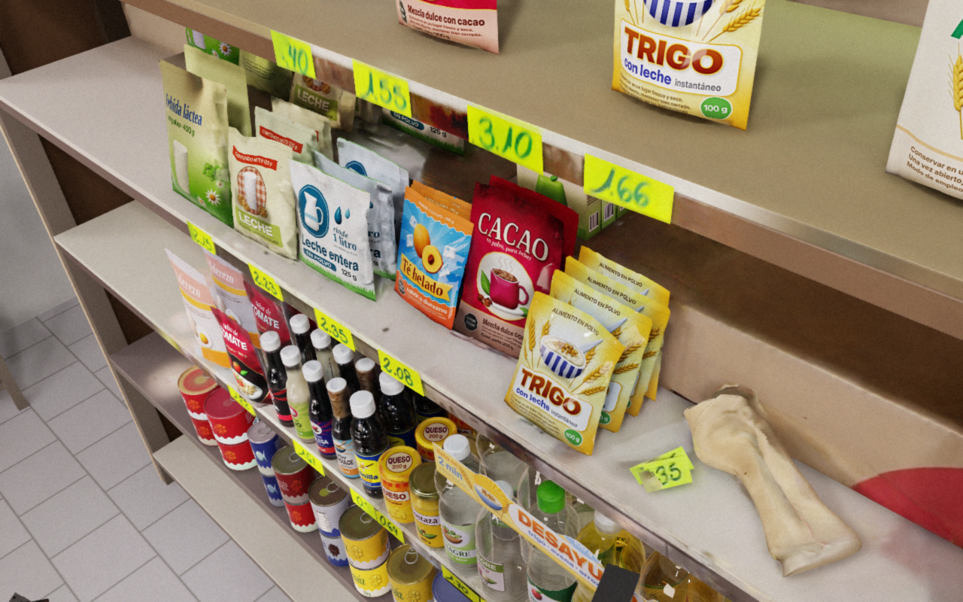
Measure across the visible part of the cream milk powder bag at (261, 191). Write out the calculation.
Actual span ≈ 14.3 cm
Edge pixels: (259, 136), (264, 246)
Span in the image = √((264 - 259)² + (246 - 136)²) = 110 px
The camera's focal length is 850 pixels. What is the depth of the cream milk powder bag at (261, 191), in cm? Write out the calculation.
Depth = focal length · actual span / span in the image = 850 · 14.3 / 110 = 110.5 cm
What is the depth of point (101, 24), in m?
1.707
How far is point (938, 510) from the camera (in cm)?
67.1
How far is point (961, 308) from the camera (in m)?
0.423
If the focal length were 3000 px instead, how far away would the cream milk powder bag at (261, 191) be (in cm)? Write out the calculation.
Depth = focal length · actual span / span in the image = 3000 · 14.3 / 110 = 390.0 cm
